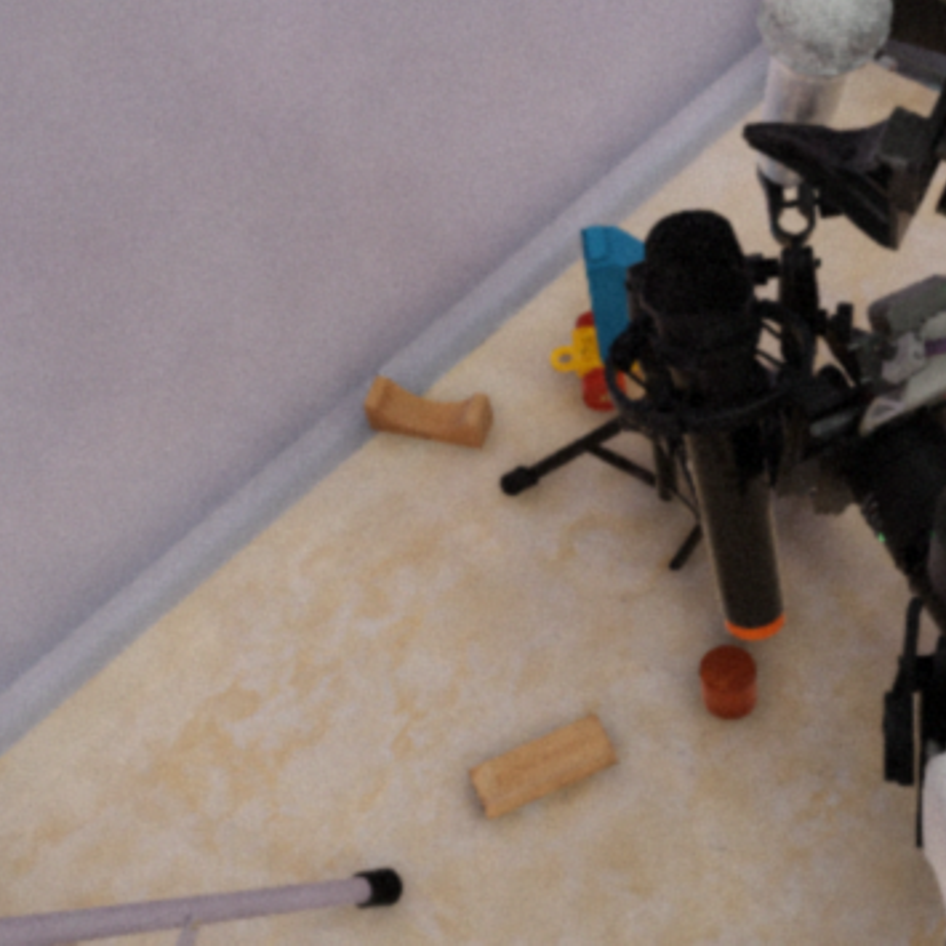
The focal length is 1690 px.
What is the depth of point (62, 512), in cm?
97.1
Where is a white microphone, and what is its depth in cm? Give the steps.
Location: (803, 22)
Edges: (757, 25), (886, 36)
Apparent size = √((886 − 757)² + (36 − 25)²) = 129 px
Actual size ≈ 4.9 cm
Depth = focal length × actual size / apparent size = 1690 × 4.9 / 129 = 64.2 cm
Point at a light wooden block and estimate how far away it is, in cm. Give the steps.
Location: (441, 419)
Edges: (365, 401), (492, 423)
Apparent size = √((492 − 365)² + (423 − 401)²) = 129 px
Actual size ≈ 8.1 cm
Depth = focal length × actual size / apparent size = 1690 × 8.1 / 129 = 106.1 cm
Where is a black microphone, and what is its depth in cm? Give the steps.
Location: (744, 539)
Edges: (706, 540), (774, 527)
Apparent size = √((774 − 706)² + (540 − 527)²) = 69 px
Actual size ≈ 3.4 cm
Depth = focal length × actual size / apparent size = 1690 × 3.4 / 69 = 83.3 cm
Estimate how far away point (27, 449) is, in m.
0.93
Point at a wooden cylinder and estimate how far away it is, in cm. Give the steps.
Location: (726, 694)
Edges: (727, 645), (727, 719)
Apparent size = 719 − 645 = 74 px
Actual size ≈ 4.0 cm
Depth = focal length × actual size / apparent size = 1690 × 4.0 / 74 = 91.4 cm
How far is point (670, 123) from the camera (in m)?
1.21
